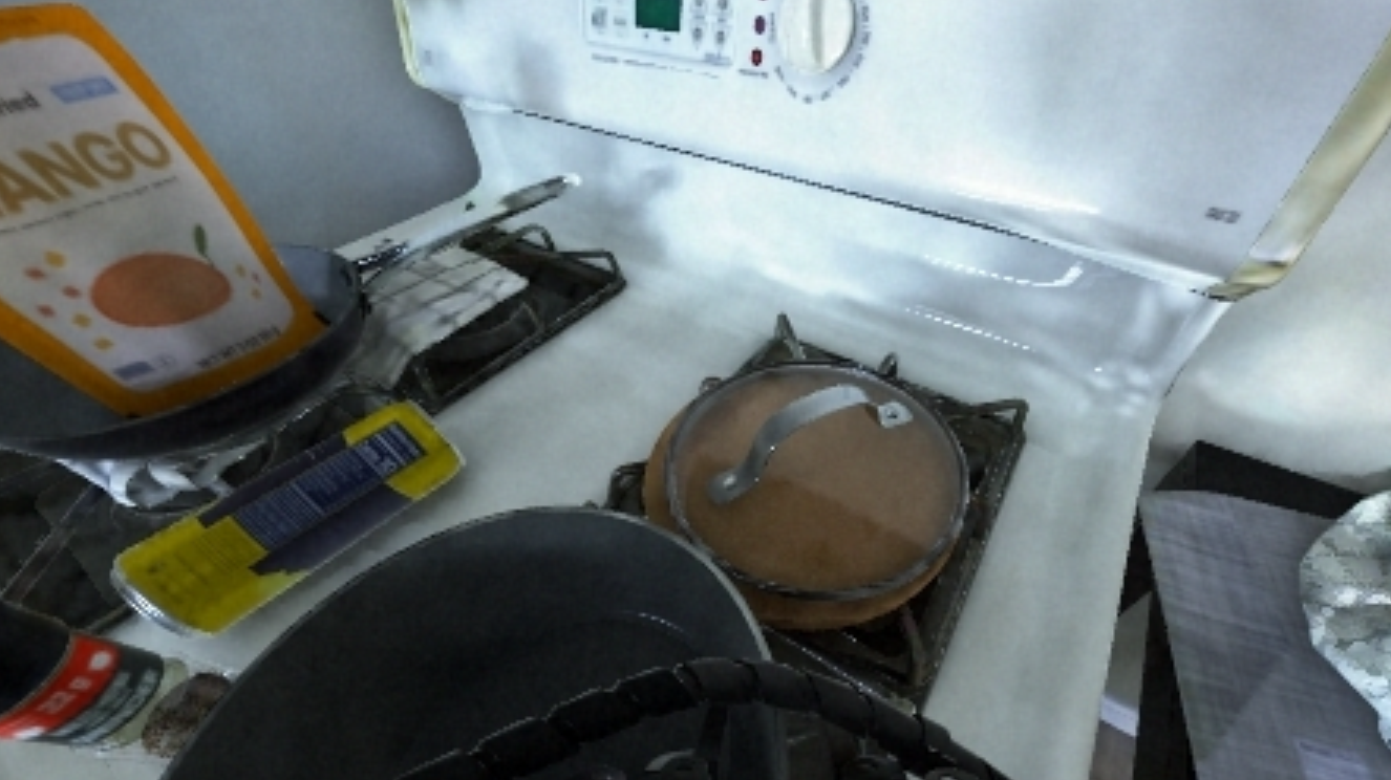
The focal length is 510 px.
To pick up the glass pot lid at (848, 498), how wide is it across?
about 16.3cm
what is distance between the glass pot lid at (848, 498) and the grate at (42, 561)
about 42.2cm
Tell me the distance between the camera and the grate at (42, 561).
about 26.8cm
